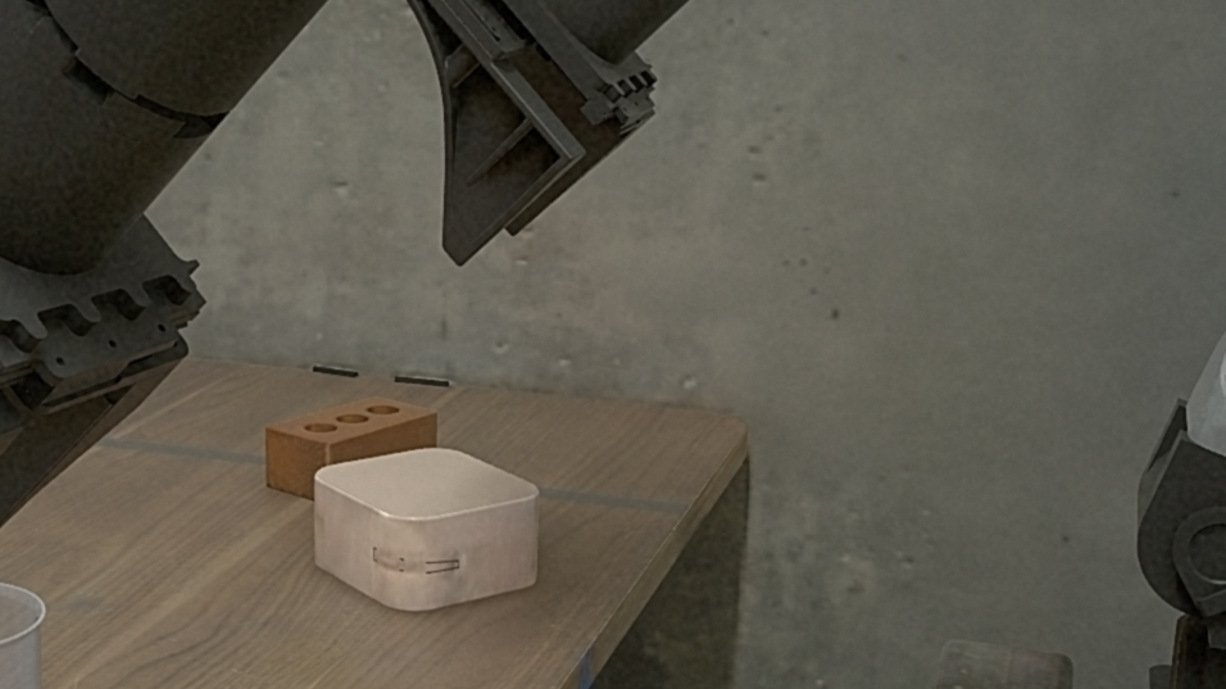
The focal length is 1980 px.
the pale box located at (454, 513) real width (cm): 12.3
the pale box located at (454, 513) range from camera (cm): 102.5
